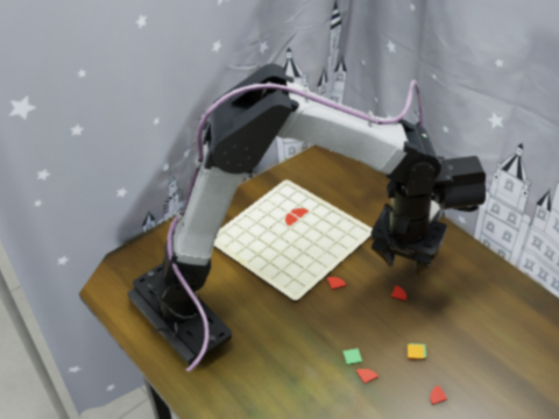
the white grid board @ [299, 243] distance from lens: 52 in
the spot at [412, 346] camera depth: 45 in
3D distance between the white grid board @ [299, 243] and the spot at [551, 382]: 19 in
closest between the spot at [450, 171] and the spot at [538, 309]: The spot at [450, 171]
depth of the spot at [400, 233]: 42 in
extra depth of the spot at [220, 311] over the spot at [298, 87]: 12 in
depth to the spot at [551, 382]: 44 in
